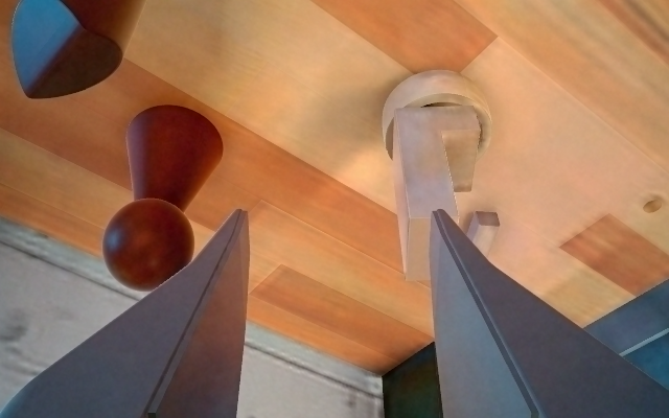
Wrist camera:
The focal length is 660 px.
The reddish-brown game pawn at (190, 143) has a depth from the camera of 25 centimetres.
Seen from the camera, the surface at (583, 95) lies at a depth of 26 centimetres.
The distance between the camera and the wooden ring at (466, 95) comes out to 24 centimetres.
